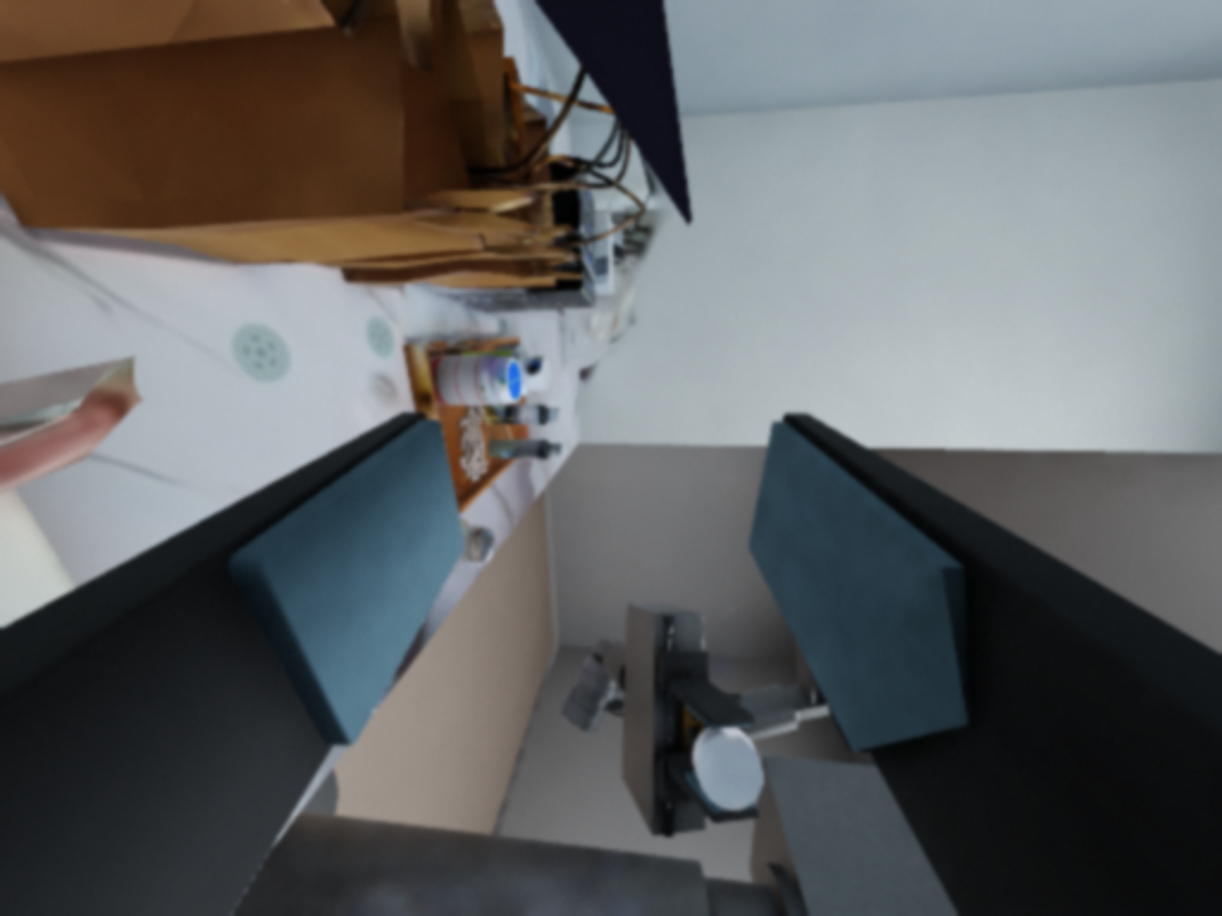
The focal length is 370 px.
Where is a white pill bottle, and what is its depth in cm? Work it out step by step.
Position in the image: (471, 373)
Edge pixels: (432, 380), (491, 380)
Apparent size = 491 − 432 = 59 px
True size ≈ 6.1 cm
Depth = focal length × true size / apparent size = 370 × 6.1 / 59 = 38.3 cm
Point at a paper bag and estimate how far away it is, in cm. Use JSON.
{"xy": [352, 275], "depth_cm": 29.3}
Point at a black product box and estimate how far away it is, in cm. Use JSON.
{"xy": [569, 289], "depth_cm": 40.6}
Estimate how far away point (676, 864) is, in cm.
34.2
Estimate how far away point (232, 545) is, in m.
0.034
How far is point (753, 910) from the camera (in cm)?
31.0
